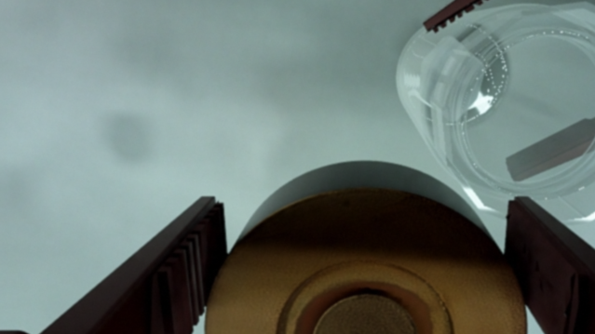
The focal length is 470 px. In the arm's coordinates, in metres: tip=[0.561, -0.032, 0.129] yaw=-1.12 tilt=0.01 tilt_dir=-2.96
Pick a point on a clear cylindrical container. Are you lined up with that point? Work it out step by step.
Clear cylindrical container: at (582, 126)
Where the gripper would land: (361, 116)
Error right in the picture ≈ 0.095 m
Error up in the picture ≈ 0.016 m (measured in the arm's xy plane; from this camera angle, the point appears below the landing spot)
Picture right, in the arm's axes = (cos(yaw), sin(yaw)) = (cos(-1.12), sin(-1.12)) = (0.436, -0.900)
Picture up, in the arm's axes = (-sin(yaw), cos(yaw)) = (0.900, 0.436)
Move = error right × picture right + error up × picture up = 0.095 × (0.436, -0.900) + 0.016 × (0.900, 0.436) = (0.056, -0.079) m
New position = tip + move = (0.561, -0.032) + (0.056, -0.079) = (0.617, -0.111) m
Length of the move = √(0.056² + (-0.079)²) = 0.097 m
Lined up (within 0.02 m)? 0.097 ≥ 0.02, so no
